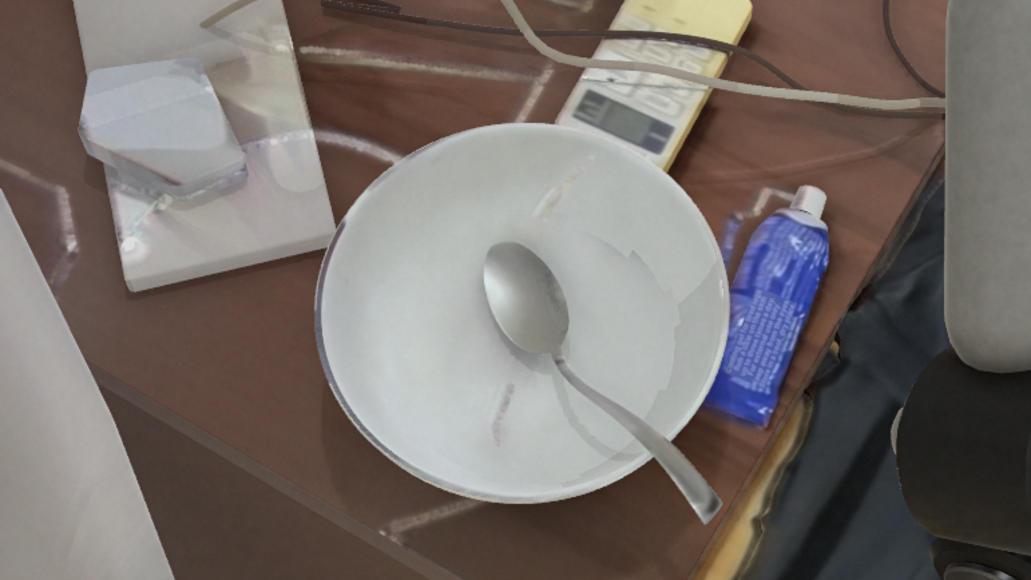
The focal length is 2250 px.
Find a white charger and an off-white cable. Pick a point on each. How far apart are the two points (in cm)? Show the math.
White charger: pixel (133, 119), depth: about 102.9 cm
Off-white cable: pixel (931, 102), depth: about 106.8 cm
Offset in the image plane: about 36.9 cm
Depth offset = 106.8 - 102.9 = 3.9 cm
Straight-line distance = sqrt(offset in the image plane^2 + depth offset^2) = sqrt(36.9^2 + 3.9^2) = 37.1 cm
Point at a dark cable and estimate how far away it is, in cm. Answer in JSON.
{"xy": [385, 12], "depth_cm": 108.9}
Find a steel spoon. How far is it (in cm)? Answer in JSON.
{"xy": [535, 330], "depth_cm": 100.4}
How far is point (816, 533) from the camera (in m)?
0.996
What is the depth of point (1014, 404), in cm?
69.1
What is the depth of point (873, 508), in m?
1.005
